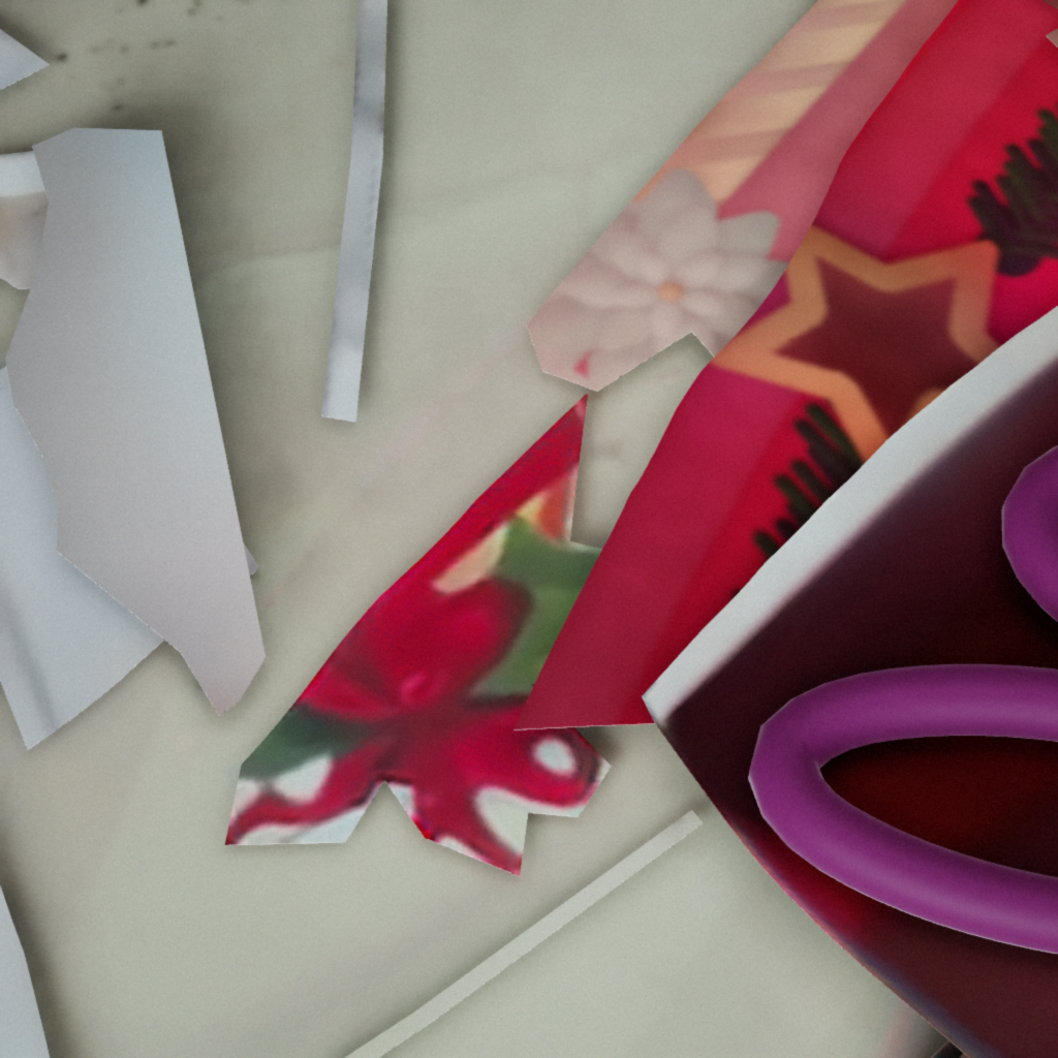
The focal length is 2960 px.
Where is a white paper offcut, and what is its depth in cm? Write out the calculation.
Location: (146, 478)
Opposite edges: (35, 444), (216, 408)
Size in pixels = sqrt((216 - 35)**2 + (444 - 408)**2) = 185 px
True size ~ 2.7 cm
Depth = focal length * true size / size in pixels = 2960 * 2.7 / 185 = 43.2 cm
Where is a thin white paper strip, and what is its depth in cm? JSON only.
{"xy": [352, 297], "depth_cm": 45.5}
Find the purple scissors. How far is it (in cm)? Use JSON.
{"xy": [908, 883], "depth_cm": 36.9}
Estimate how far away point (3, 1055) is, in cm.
38.6
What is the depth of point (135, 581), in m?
0.421
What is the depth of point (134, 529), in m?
0.426
